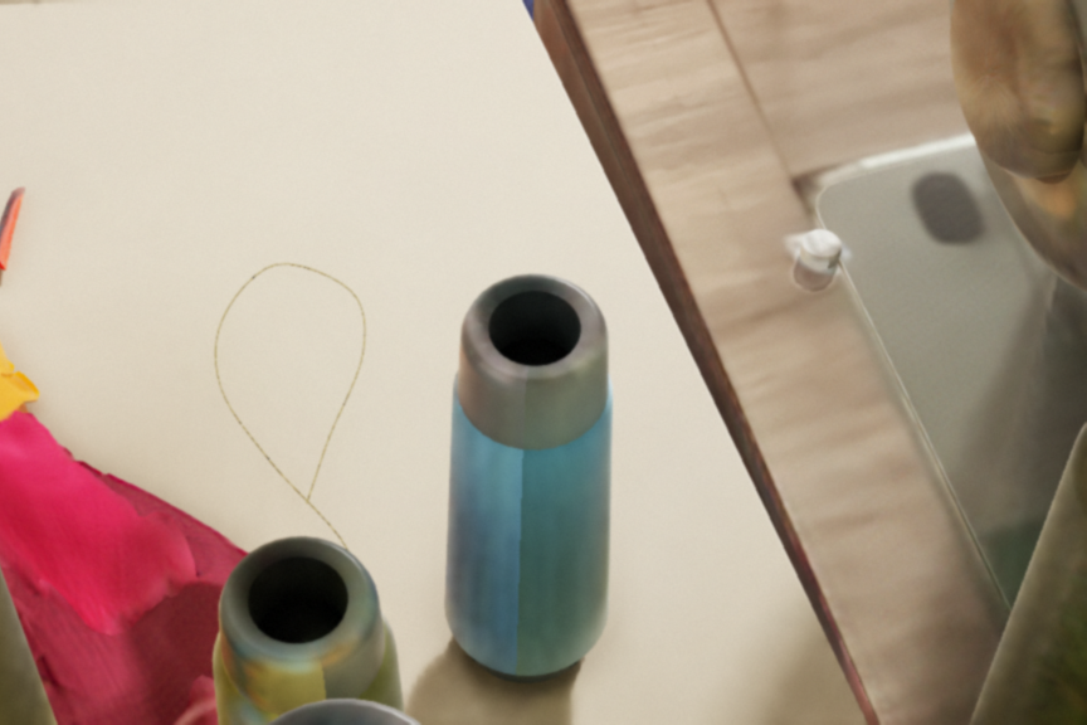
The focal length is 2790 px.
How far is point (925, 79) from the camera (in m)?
0.935
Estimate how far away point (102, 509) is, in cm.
77.0
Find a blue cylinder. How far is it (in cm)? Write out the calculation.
Location: (552, 447)
Edge pixels: (449, 475), (611, 480)
Apparent span = sqrt((611 - 449)^2 + (480 - 475)^2) = 162 px
True span: about 3.9 cm
Depth = focal length * true span / apparent span = 2790 * 3.9 / 162 = 67.2 cm
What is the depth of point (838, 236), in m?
0.895
